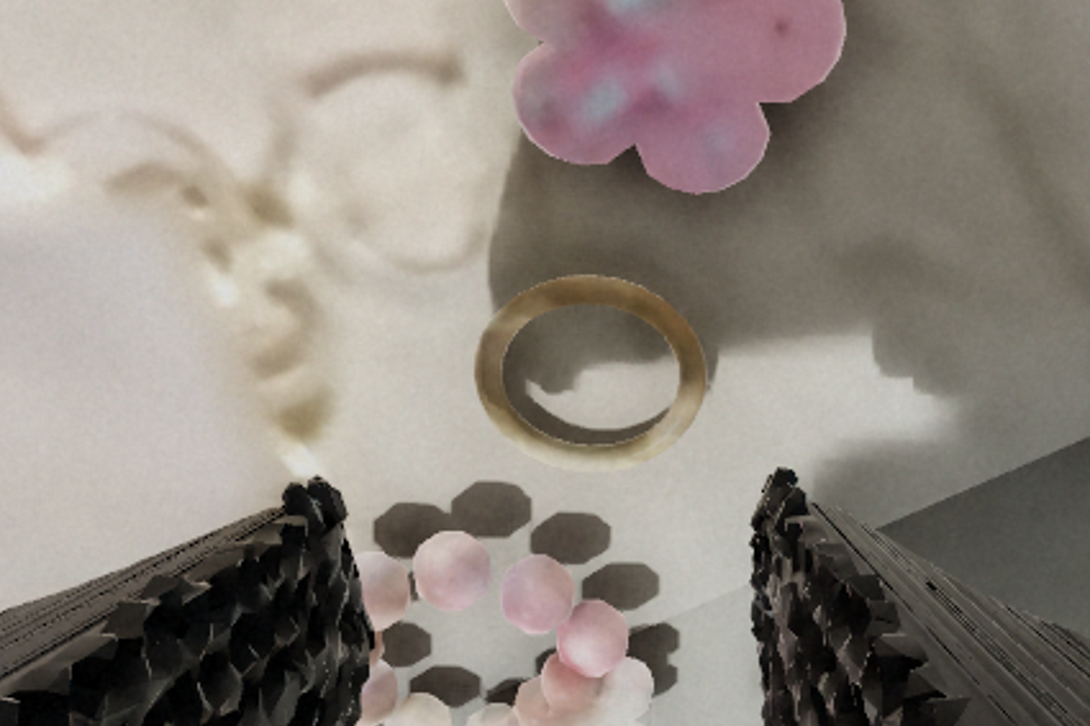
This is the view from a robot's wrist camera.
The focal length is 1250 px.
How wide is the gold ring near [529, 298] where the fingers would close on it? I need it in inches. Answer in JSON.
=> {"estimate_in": 0.9}
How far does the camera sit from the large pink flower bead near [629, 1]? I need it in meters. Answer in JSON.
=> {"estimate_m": 0.098}
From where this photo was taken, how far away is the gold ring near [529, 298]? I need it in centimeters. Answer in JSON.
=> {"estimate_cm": 11.8}
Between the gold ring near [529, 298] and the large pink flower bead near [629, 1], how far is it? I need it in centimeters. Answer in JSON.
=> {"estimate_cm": 3.1}
